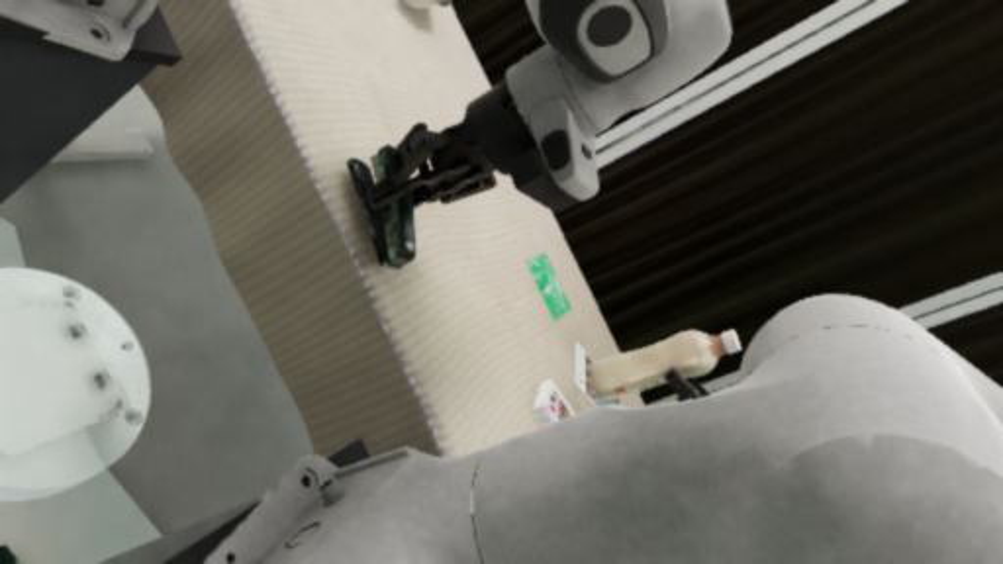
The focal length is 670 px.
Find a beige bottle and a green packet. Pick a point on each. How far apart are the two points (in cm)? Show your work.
Beige bottle: at (629, 378), depth: about 97.2 cm
Green packet: at (539, 271), depth: about 100.6 cm
Difference across the image: about 20.2 cm
Depth difference = 100.6 - 97.2 = 3.4 cm
Total distance = sqrt(difference across the image^2 + depth difference^2) = sqrt(20.2^2 + 3.4^2) = 20.5 cm
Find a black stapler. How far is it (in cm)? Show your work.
Pixel: (392, 247)
Edge pixels: (364, 216), (413, 200)
Apparent span = sqrt((413 - 364)^2 + (216 - 200)^2) = 52 px
True span: about 4.9 cm
Distance from the camera = focal length * true span / apparent span = 670 * 4.9 / 52 = 63.1 cm
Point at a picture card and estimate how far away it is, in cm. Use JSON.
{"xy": [584, 361], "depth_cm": 101.5}
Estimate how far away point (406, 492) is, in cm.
40.1
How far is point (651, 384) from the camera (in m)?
0.979
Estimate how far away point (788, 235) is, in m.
1.373
